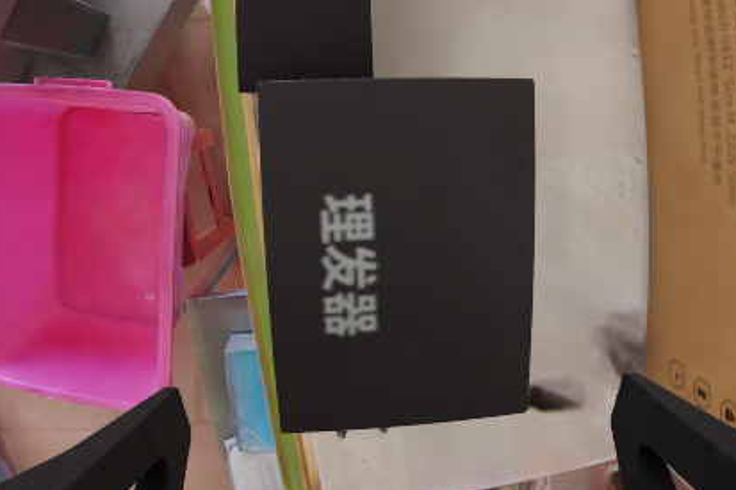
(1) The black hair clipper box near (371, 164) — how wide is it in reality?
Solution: 6.1 centimeters.
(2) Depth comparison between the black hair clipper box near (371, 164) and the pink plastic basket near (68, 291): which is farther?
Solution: The pink plastic basket.
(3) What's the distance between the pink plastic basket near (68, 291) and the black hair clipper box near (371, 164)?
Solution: 126.8 centimeters.
